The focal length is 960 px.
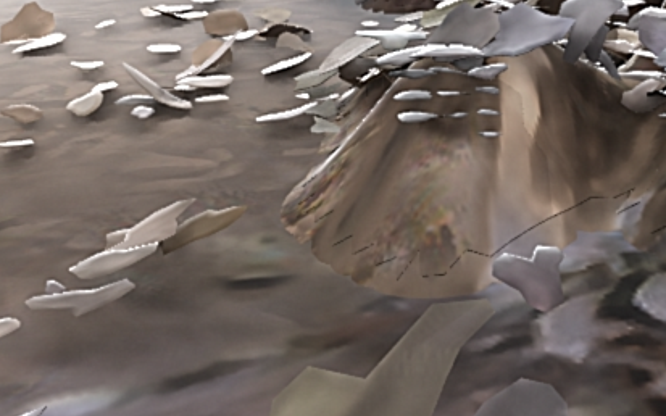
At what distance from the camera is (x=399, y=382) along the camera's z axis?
0.771ft

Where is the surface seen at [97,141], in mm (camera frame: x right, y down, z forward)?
(-115, -33, 471)

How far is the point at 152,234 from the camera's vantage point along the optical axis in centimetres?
33.4

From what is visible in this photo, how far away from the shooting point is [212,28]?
0.64 meters

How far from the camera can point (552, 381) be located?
0.911ft

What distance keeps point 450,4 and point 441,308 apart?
0.550 ft

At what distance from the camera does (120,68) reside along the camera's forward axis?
582 millimetres

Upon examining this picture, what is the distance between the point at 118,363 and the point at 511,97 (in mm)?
167

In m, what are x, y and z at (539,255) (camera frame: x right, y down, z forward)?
(0.054, 0.012, 0.256)

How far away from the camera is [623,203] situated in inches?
14.00

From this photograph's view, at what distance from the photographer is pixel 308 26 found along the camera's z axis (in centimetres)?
63.4

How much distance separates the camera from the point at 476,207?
0.34 m

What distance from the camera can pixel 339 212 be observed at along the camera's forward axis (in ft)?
1.18

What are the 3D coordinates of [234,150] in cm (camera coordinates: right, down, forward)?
(-4.5, -2.7, 44.4)

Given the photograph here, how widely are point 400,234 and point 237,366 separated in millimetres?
76
